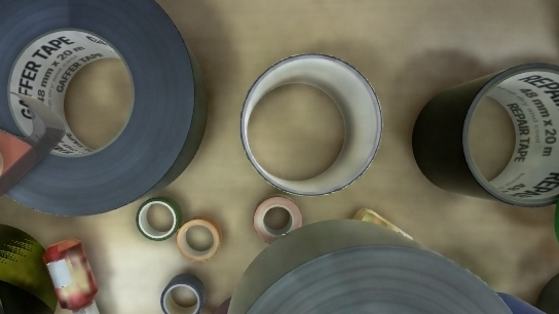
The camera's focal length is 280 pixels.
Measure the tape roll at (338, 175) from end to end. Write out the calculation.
Physical size ≈ 8.3 cm
Endpoints: (260, 175), (362, 73)
Size in pixels = sqrt((362 - 260)^2 + (175 - 73)^2) = 144 px
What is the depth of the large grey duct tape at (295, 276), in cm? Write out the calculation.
Physical size ≈ 11.8 cm
Endpoints: (230, 302), (504, 302)
Size in pixels = 504 - 230 = 274 px
Distance = focal length * physical size / size in pixels = 280 * 11.8 / 274 = 12.1 cm
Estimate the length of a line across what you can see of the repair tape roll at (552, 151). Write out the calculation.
Physical size ≈ 8.3 cm
Endpoints: (495, 202), (523, 63)
Size in pixels = sqrt((523 - 495)^2 + (202 - 63)^2) = 142 px
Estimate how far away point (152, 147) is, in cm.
17.3
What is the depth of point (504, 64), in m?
0.217
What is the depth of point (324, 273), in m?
0.116
